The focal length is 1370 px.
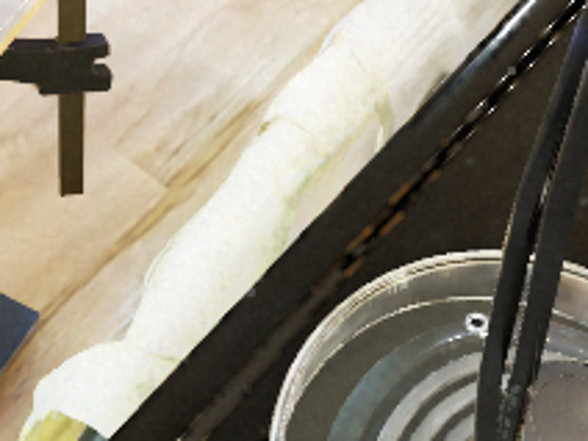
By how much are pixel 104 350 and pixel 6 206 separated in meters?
1.041

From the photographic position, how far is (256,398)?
1.822ft

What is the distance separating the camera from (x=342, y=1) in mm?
1908

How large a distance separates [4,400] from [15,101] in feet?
1.303

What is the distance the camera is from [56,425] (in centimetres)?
64.6

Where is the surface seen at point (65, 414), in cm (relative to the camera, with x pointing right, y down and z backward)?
(-10.4, 8.9, -63.8)

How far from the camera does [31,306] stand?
61.77 inches

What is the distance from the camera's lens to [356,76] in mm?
733

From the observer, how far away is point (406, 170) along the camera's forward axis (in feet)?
2.048

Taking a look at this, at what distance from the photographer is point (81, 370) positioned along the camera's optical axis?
0.619 m

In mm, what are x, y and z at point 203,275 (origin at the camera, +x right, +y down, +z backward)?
(-42, 26, -652)

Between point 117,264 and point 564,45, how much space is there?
3.264 feet

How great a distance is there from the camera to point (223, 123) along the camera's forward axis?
1.756 m

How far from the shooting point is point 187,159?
5.630 feet

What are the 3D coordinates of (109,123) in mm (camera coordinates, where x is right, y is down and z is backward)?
(-224, -119, -1722)

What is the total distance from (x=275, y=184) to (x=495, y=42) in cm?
13.0
